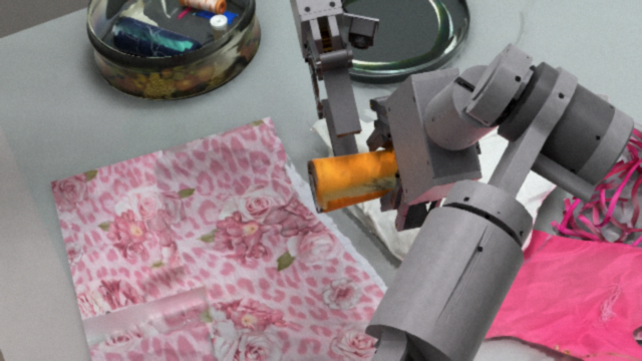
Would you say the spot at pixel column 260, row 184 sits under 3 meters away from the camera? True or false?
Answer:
true
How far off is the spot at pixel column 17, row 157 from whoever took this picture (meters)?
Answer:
approximately 1.78 meters
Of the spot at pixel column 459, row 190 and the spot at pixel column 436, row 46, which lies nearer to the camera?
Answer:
the spot at pixel column 459, row 190
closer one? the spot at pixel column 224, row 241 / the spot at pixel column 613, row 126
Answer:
the spot at pixel column 613, row 126
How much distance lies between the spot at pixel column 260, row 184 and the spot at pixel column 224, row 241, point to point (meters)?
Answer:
approximately 0.08 meters
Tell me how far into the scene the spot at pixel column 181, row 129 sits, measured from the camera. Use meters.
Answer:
approximately 1.78 meters
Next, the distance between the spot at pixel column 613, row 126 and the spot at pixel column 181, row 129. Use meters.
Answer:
approximately 0.77 meters
